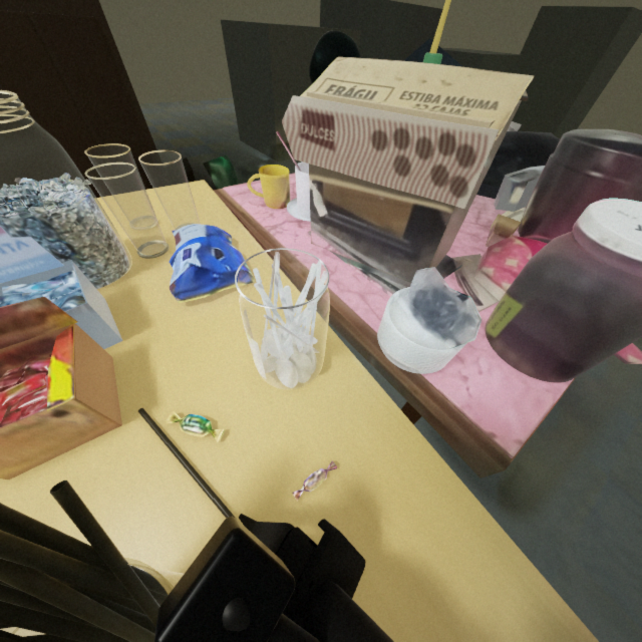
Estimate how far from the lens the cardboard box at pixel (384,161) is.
30.6cm

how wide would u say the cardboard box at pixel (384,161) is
25.2cm

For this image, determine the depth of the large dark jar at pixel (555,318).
28.6cm

